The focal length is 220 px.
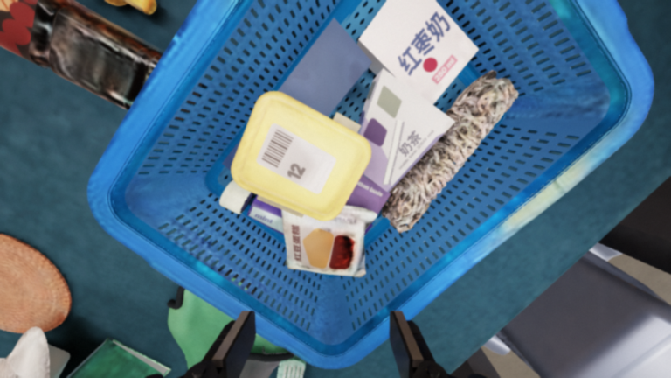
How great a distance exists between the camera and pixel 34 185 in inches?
10.22

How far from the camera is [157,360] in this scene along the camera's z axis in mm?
333

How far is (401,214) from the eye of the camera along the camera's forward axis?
0.727 ft

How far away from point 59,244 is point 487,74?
517 mm

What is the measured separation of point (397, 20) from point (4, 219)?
1.607 feet

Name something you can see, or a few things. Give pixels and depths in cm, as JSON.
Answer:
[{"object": "yellow lidded tub", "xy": [282, 148], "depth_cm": 15.4}, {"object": "blue basket", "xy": [126, 196], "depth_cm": 17.7}, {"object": "slate-blue box", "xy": [336, 76], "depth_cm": 19.4}]

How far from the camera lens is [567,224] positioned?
11.06 inches

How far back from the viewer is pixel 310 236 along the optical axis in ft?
0.737

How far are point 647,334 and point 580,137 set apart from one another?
36.5cm

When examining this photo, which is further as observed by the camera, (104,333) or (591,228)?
(104,333)

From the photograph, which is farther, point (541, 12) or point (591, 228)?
point (591, 228)

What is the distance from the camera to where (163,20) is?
0.217 meters

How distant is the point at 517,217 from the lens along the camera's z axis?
17.7 cm

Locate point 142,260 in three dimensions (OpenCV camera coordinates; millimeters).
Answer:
(-247, 91, 288)

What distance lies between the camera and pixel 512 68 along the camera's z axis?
194 mm

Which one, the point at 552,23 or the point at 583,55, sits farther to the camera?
the point at 552,23

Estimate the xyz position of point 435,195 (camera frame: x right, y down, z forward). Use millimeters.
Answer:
(99, 6, 221)

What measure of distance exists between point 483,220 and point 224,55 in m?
0.235
